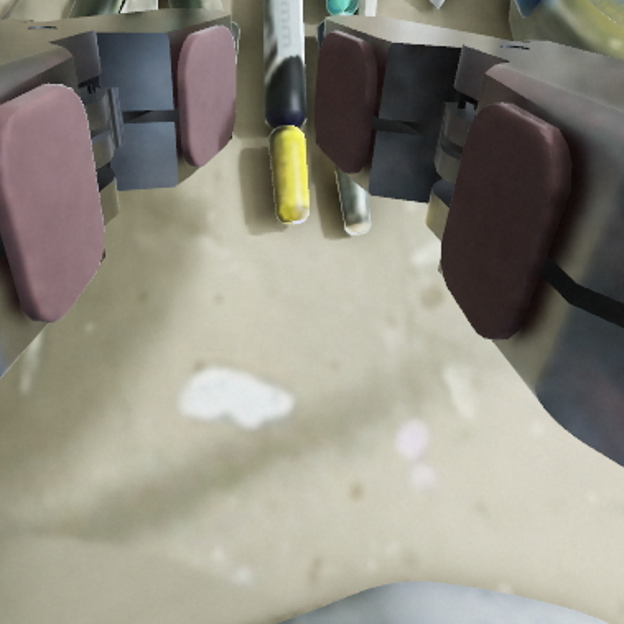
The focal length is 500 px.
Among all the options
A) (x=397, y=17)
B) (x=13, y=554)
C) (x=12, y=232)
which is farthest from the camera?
(x=397, y=17)

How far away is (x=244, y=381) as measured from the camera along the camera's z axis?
0.19m

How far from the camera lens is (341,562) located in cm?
18.3

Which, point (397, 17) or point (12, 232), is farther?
point (397, 17)

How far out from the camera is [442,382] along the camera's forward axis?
7.59 inches

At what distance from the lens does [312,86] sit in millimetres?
201

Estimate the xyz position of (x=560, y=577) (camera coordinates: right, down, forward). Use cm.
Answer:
(8.2, 8.6, 18.9)

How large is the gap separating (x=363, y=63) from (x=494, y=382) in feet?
0.44

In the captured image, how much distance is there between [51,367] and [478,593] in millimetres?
165

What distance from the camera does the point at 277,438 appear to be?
0.19 meters

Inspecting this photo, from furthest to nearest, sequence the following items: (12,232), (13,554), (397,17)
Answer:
(397,17), (13,554), (12,232)

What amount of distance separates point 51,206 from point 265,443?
0.14 m

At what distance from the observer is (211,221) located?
19.2cm

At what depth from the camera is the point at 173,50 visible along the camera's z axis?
9.2 cm

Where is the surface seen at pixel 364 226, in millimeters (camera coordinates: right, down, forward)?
(19, -34, 186)

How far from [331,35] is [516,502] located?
166 mm

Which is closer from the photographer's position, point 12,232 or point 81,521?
point 12,232

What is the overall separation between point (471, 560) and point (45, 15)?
27.3 centimetres

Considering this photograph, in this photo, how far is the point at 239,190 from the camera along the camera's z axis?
0.19m

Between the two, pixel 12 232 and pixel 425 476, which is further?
pixel 425 476

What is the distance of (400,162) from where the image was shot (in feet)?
0.35

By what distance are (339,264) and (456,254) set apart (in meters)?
0.12

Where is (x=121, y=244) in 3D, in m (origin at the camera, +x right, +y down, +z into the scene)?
(-0.075, -0.028, 0.188)
